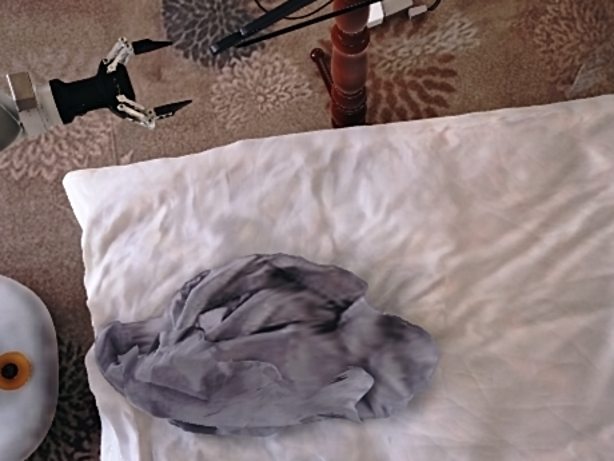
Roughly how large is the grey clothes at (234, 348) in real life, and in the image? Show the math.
True size ≈ 68.3 cm
Edge pixels: (97, 366), (417, 325)
Size in pixels = √((417 − 97)² + (366 − 325)²) = 323 px
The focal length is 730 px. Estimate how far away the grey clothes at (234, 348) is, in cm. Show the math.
Distance = focal length × true size ÷ size in pixels = 730 × 68.3 ÷ 323 = 154.4 cm
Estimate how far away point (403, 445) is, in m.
1.605
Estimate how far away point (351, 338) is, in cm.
156.1
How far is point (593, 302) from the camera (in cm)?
172.1
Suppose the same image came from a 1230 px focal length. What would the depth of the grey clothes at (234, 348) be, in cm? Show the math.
Distance = focal length × true size ÷ size in pixels = 1230 × 68.3 ÷ 323 = 260.1 cm
